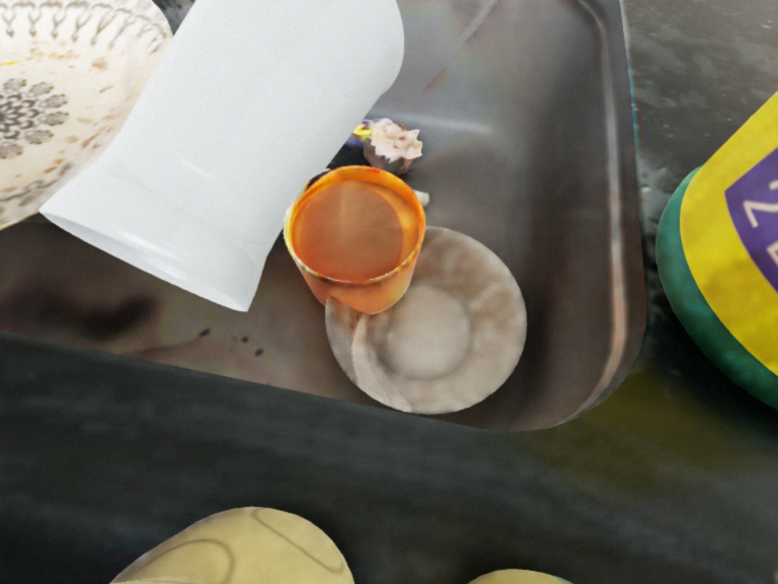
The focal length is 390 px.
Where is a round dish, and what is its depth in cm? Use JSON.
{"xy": [468, 307], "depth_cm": 29.8}
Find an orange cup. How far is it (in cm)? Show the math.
Pixel: (335, 233)
Edges: (282, 224), (420, 249)
Span in the image = √((420 - 282)² + (249 - 224)²) = 140 px
Actual span ≈ 9.1 cm
Depth = focal length × actual span / span in the image = 390 × 9.1 / 140 = 25.4 cm
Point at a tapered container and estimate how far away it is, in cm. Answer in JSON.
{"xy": [261, 64], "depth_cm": 22.6}
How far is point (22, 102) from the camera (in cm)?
29.3
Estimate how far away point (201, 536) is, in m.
0.078
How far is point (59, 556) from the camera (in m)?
0.111
